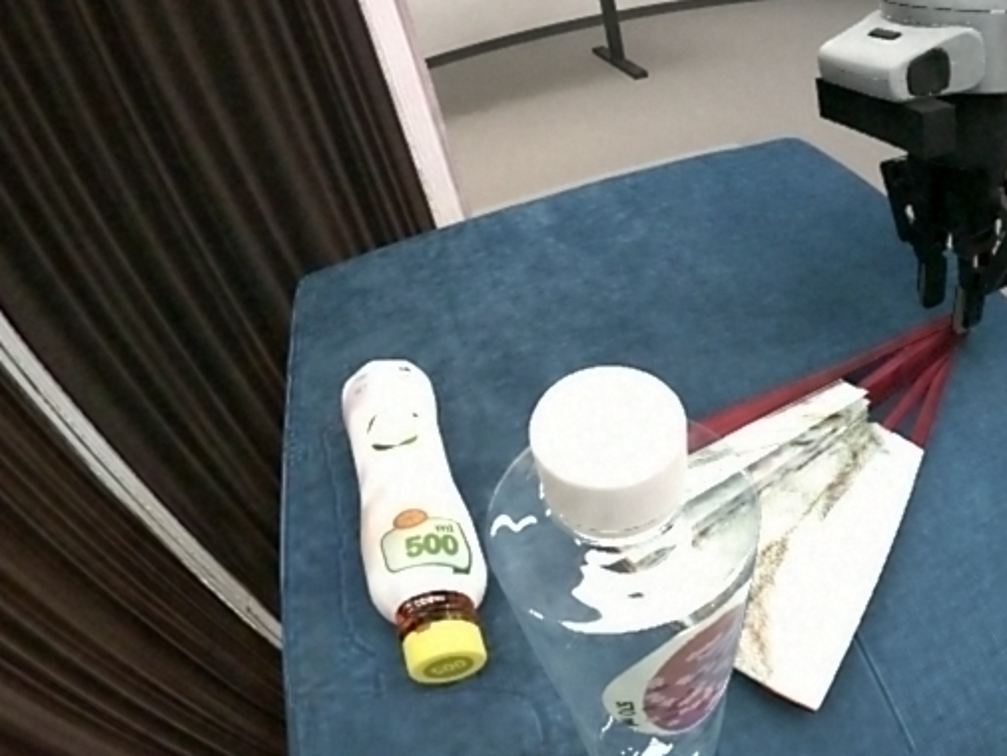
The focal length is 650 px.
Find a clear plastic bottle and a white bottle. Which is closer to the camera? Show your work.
Clear plastic bottle: at (629, 677), depth ≈ 13.5 cm
White bottle: at (415, 525), depth ≈ 33.2 cm
Depths: 13.5 < 33.2
Closer: clear plastic bottle
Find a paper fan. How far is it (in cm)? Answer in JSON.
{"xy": [814, 445], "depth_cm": 35.7}
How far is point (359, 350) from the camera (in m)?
0.546
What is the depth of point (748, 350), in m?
0.443
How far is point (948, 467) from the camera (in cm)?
33.9
